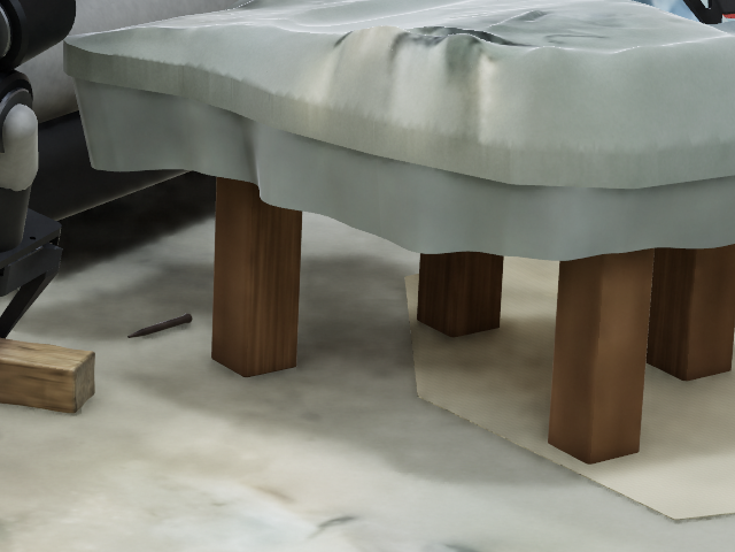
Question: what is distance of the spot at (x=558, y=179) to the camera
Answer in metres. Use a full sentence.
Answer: The spot at (x=558, y=179) lies at roughly 1.88 meters from the camera.

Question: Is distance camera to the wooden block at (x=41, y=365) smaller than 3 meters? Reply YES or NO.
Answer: YES

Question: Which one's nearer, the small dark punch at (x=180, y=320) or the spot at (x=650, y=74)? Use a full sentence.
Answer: Between the small dark punch at (x=180, y=320) and the spot at (x=650, y=74), the one closer to the camera is the spot at (x=650, y=74).

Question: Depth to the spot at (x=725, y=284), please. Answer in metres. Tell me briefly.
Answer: The depth of the spot at (x=725, y=284) is 2.13 meters.

